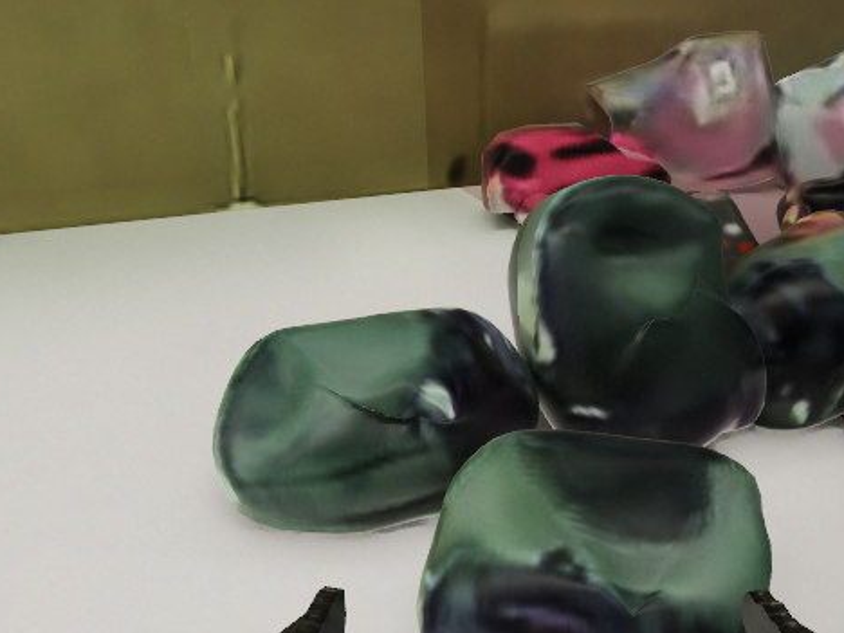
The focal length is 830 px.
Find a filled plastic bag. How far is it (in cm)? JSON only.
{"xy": [677, 110], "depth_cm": 119.1}
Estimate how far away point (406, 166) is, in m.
1.243
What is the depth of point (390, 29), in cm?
115.8
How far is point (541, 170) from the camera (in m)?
1.044
